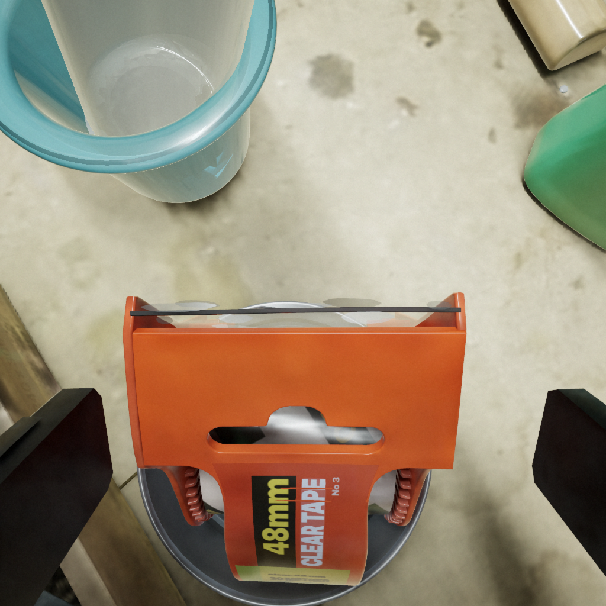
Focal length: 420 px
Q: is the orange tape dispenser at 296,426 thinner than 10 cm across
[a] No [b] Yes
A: b
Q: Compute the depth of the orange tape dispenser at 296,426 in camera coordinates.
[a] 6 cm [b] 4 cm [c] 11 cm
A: c
